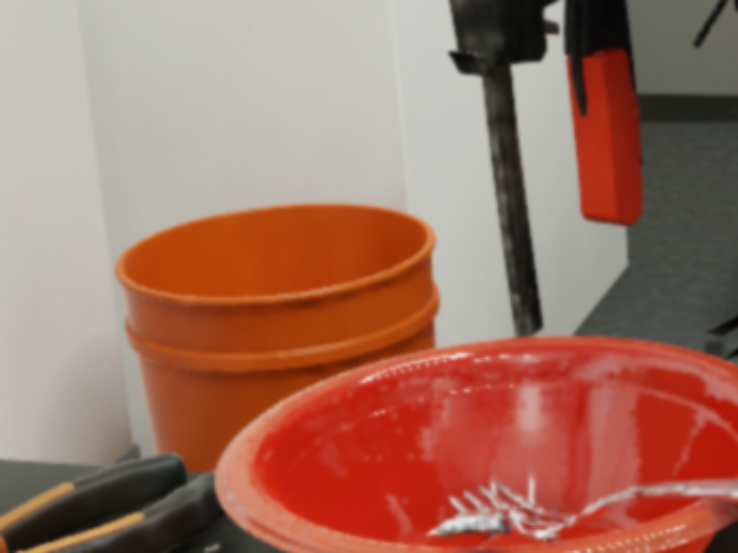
Which lies at the greater depth: the surface at (230, 249) or the surface at (622, 124)? Format: JSON -> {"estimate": "surface at (230, 249)"}
Estimate the real-world distance between the surface at (622, 124) and the surface at (341, 3). Use m. Format: JSON -> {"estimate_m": 1.52}
Is it the surface at (203, 530) or the surface at (500, 28) that's farther from the camera? Format: JSON -> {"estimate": "surface at (500, 28)"}
Tell me the distance between the camera and the surface at (360, 62). Use m. Format: JSON -> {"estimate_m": 2.55}
How far from the camera would you say the surface at (430, 218) is? Use m. Format: JSON -> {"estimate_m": 2.65}
Quick one: depth of the surface at (341, 3)? Use m. Format: JSON -> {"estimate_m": 2.54}
How far apart, point to point, are the surface at (500, 28) and the surface at (230, 249)? Use m. Format: JSON -> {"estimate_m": 1.56}
